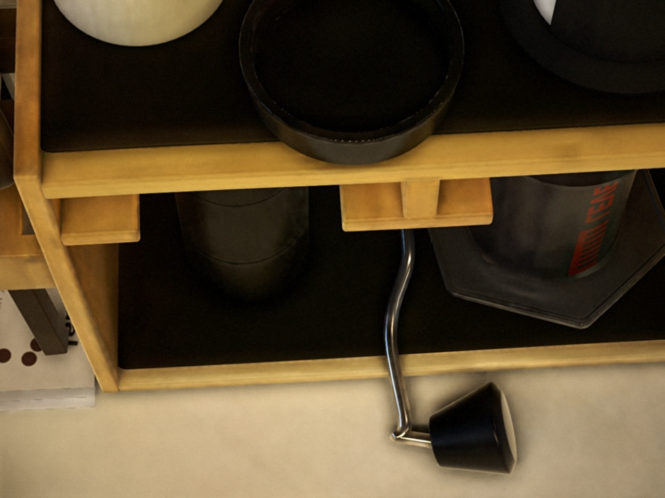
Camera-to-point [225, 432] range? Reply in plain English.
Somewhere near 26.9 inches.
Tell me which of point [218, 398] and point [435, 74] is more distant from the lens. Reply in plain English.
Point [218, 398] is the more distant one.
in the picture how much farther away point [430, 456] is than point [465, 11]
Reply in plain English.
Something like 5.6 inches.
How far away from the viewer does point [364, 31] sit? Reply in plain English.
Roughly 21.0 inches.
In three-dimensional space, how far apart are point [364, 31] and point [496, 108]? Reply in plain English.
roughly 2.0 inches
